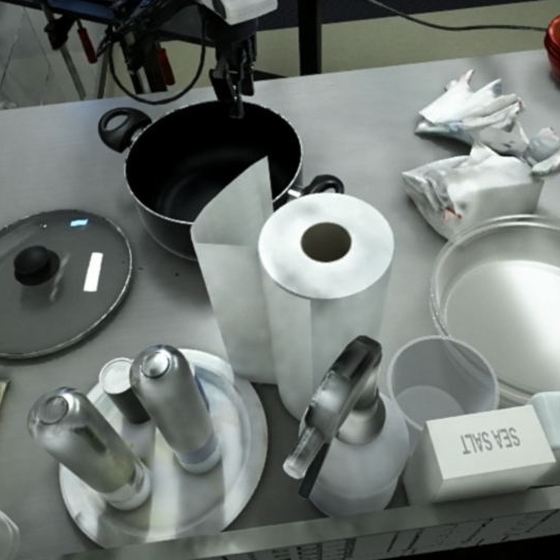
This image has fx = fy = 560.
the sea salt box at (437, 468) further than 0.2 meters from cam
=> Yes.
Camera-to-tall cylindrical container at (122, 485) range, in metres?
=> 0.550
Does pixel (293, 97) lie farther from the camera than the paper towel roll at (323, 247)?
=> Yes.
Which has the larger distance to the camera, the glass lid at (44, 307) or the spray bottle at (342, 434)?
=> glass lid
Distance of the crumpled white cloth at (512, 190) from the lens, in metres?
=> 0.760
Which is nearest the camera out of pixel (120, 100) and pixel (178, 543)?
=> pixel (178, 543)
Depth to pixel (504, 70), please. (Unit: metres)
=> 1.003
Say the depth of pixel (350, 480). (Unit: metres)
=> 0.484
